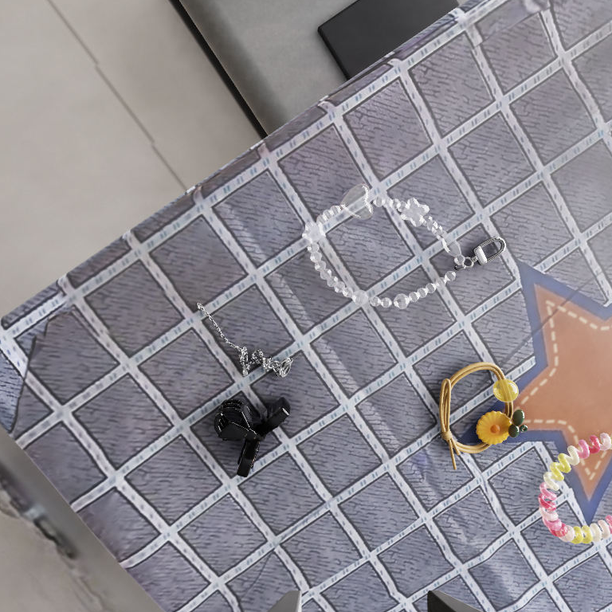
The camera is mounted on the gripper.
The point at (x=377, y=21) lies at a distance from the clear bead strand near (x=362, y=208) of about 51.4 centimeters.
The point at (x=283, y=465) lies at a distance from the silver chain necklace near (x=261, y=356) of about 6.6 centimeters.
The point at (x=292, y=529) lies at a distance from the yellow hair tie near (x=492, y=424) of about 12.9 centimeters.
The point at (x=475, y=518) lies at a distance from the point at (x=311, y=510) of about 9.8 centimeters.
The point at (x=505, y=102) lies at a distance from the point at (x=282, y=440) of about 21.9 centimeters.
The clear bead strand near (x=362, y=208) is at a depth of 19.9 centimeters.
